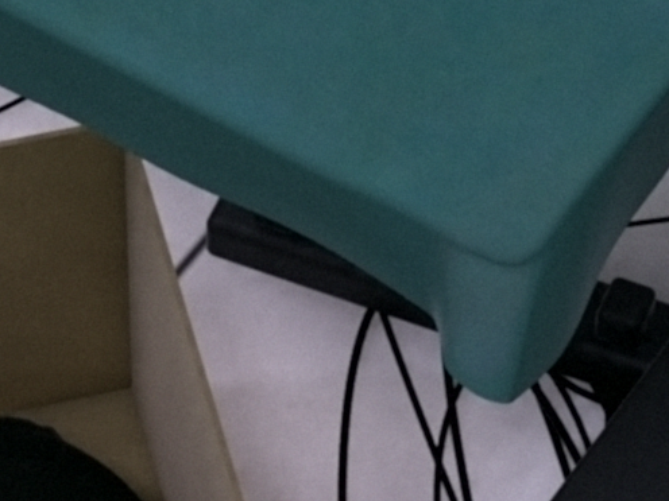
> depth check: pixel 588,222 vs pixel 572,494, which is farther
pixel 572,494
> Of the two, pixel 96,447 and pixel 395,152, which one is farther back?
pixel 96,447
> What is the depth value of pixel 545,286?
about 1.76 m
